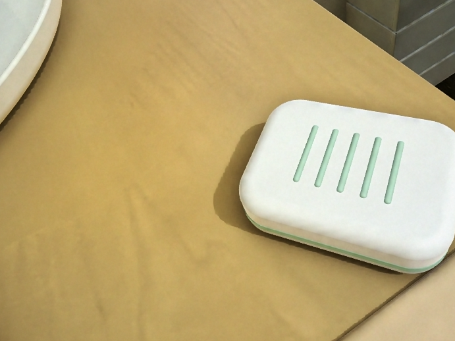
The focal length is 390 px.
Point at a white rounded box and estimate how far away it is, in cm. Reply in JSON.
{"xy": [411, 187], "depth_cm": 9.9}
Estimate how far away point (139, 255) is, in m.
0.123
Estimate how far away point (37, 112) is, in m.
0.170
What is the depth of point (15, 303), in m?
0.122
